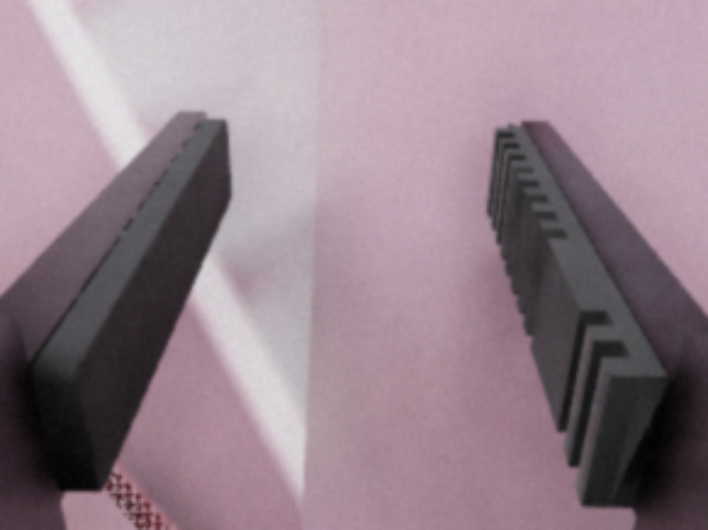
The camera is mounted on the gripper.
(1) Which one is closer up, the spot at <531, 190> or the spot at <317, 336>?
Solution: spot at <531, 190>
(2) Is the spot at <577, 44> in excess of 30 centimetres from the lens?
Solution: No
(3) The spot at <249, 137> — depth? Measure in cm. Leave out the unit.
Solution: 11.7
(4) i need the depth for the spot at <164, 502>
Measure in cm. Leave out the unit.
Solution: 10.2
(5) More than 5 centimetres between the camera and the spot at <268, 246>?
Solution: Yes
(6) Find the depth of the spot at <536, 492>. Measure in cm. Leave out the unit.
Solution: 9.8
